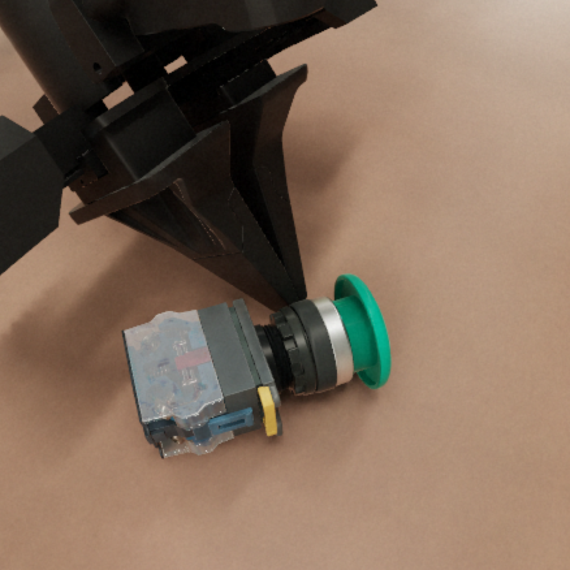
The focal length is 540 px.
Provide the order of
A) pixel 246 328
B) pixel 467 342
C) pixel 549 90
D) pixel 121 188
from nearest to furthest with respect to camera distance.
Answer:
pixel 121 188 < pixel 246 328 < pixel 467 342 < pixel 549 90

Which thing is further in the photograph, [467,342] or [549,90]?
[549,90]

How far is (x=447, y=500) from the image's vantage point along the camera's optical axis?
15.7 cm

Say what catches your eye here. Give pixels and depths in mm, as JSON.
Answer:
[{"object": "green button", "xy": [199, 400], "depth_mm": 144}]

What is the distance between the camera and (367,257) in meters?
0.22

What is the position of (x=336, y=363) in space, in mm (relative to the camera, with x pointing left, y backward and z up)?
(-15, -159, -23)

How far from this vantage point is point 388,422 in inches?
6.90

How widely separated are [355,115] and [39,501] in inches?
9.93

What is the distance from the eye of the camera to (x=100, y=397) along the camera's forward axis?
176mm

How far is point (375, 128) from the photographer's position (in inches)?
11.36

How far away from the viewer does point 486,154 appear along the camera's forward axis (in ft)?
0.92

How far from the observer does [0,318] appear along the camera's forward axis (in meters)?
0.20

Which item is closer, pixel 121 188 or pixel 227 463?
pixel 121 188

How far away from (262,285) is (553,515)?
0.13m

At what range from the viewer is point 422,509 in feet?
0.51

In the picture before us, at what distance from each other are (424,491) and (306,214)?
0.429 ft

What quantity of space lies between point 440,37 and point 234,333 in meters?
0.34

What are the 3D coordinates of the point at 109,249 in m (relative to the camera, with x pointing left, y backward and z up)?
(0.075, -0.222, 0.016)
